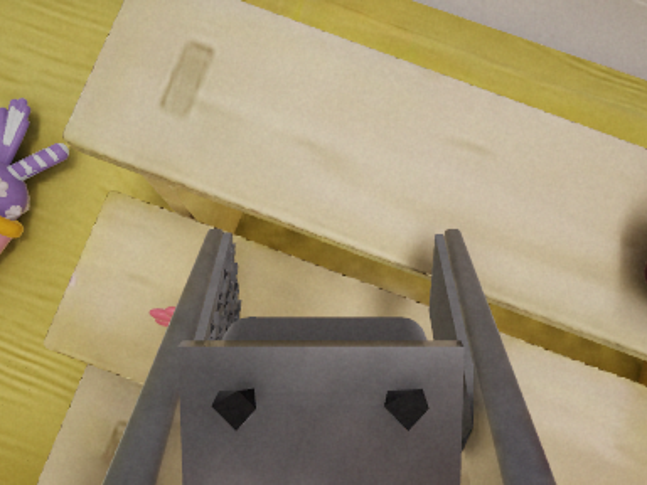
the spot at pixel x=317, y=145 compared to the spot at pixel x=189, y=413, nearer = The spot at pixel x=189, y=413
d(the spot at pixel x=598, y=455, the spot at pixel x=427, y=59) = 0.23 metres
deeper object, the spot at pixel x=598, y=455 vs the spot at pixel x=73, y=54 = The spot at pixel x=73, y=54
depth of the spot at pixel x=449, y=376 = 0.07 metres
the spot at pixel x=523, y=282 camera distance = 0.21 metres
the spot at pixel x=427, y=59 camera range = 0.39 metres
